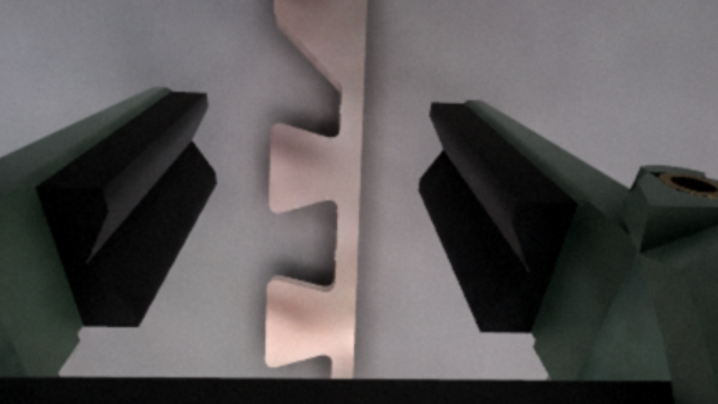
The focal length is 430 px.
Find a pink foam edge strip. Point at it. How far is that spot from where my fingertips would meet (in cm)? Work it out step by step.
Where the fingertips would meet: at (319, 140), depth ≈ 10.0 cm
Pink foam edge strip: at (324, 167), depth ≈ 12.7 cm
Ahead = object depth - fingertip depth = 12.7 - 10.0 = 2.7 cm
Right of the fingertips ≈ 0.0 cm
Down from the fingertips ≈ 0.2 cm
Straight-line distance = √(ahead² + right² + down²) = √(2.7² + 0.0² + 0.2²) = 2.7 cm
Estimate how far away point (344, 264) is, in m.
0.129
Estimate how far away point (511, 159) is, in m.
0.064
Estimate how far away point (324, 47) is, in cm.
12.4
